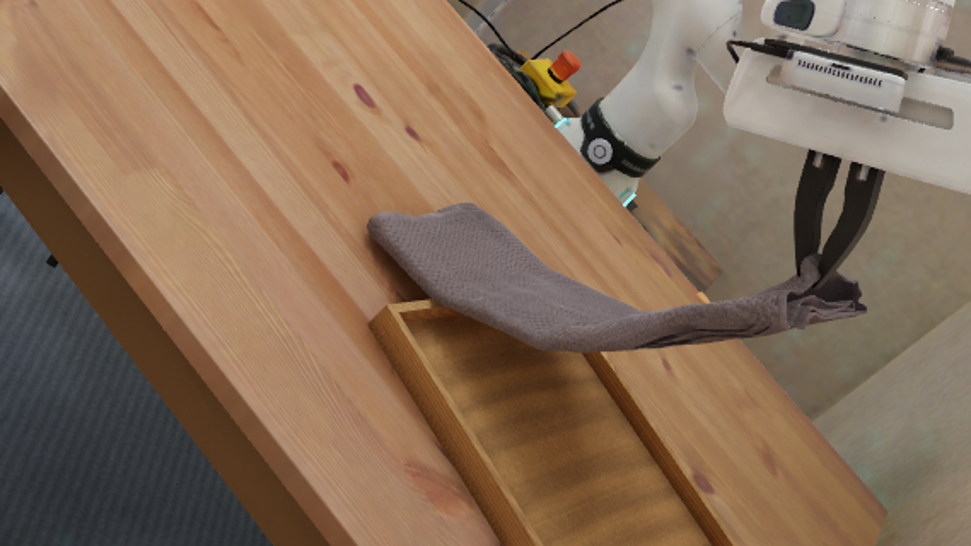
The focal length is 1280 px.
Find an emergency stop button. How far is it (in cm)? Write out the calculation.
Pixel: (543, 81)
Opposite edges: (546, 59), (571, 99)
Size in the image = √((571 - 546)² + (99 - 59)²) = 47 px
Real size ≈ 7.5 cm
Distance from the camera = focal length × real size / size in the image = 1280 × 7.5 / 47 = 204.3 cm
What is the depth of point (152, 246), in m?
0.89
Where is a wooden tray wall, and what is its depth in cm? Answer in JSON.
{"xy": [413, 369], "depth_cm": 97.4}
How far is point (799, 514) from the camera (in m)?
1.29
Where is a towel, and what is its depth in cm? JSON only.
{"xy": [504, 270], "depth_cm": 113.3}
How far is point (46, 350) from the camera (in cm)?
176.1
